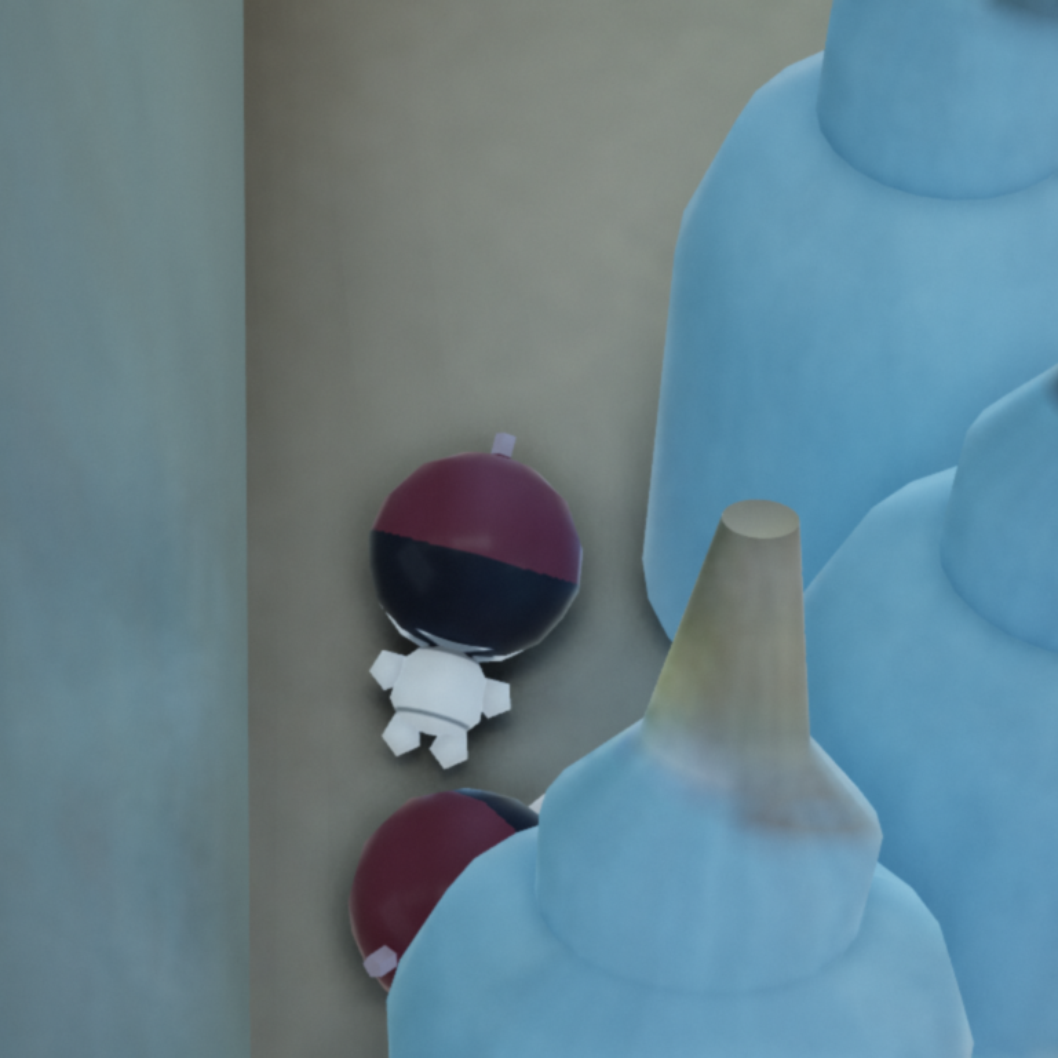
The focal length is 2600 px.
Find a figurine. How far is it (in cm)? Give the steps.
Location: (488, 536)
Edges: (474, 452), (477, 723)
Size in pixels = √((477 - 474)² + (723 - 452)²) = 271 px
Physical size ≈ 2.6 cm
Distance = focal length · physical size / size in pixels = 2600 · 2.6 / 271 = 24.9 cm
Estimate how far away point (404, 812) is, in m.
0.23
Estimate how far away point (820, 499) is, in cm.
22.3
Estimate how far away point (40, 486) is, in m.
0.16
